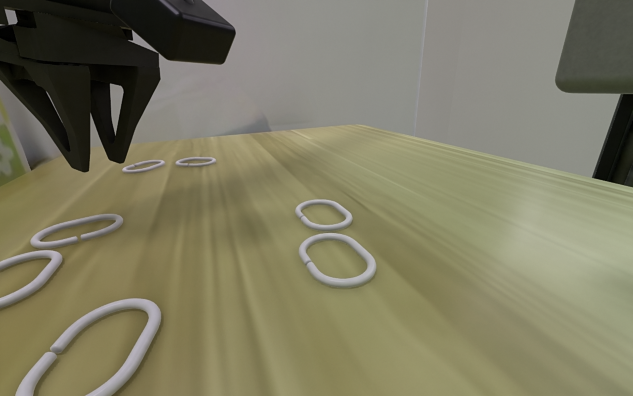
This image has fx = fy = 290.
Can you tell how far the white plastic ring near (137, 303) is from the camera?
1: 137 mm
2: 69 mm
3: 547 mm
4: 274 mm
Answer: 1
Can you tell how far pixel (79, 222) is from the camera?
1: 486 mm
2: 106 mm
3: 227 mm
4: 50 mm
Answer: 3
Can you tell how far pixel (17, 56) is from the camera?
1: 79 mm
2: 153 mm
Answer: 2
Can you tell how far pixel (579, 53) is from the camera?
1: 1066 mm
2: 617 mm
3: 358 mm
Answer: 3
Can you tell how far pixel (108, 156) is from the camera?
1: 228 mm
2: 1320 mm
3: 735 mm
4: 409 mm
Answer: 1
